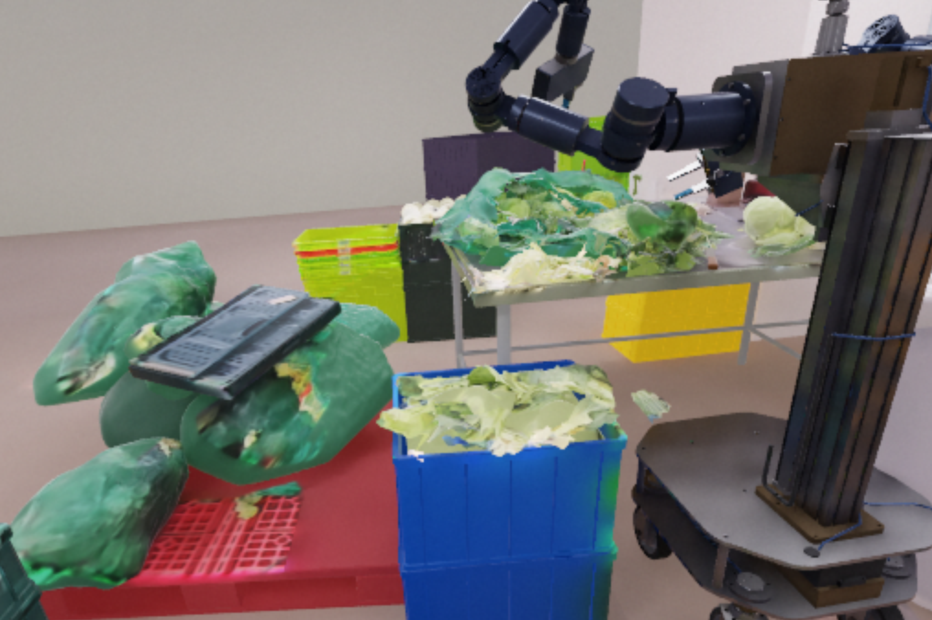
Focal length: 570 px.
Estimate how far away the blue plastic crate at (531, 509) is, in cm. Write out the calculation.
Physical size ≈ 49.1 cm
Opposite edges: (398, 501), (618, 490)
Apparent size = sqrt((618 - 398)^2 + (501 - 490)^2) = 220 px
Depth = focal length * physical size / apparent size = 570 * 49.1 / 220 = 127.2 cm
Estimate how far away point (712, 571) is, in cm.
133.3
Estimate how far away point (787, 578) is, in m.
1.292
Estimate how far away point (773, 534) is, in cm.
123.0
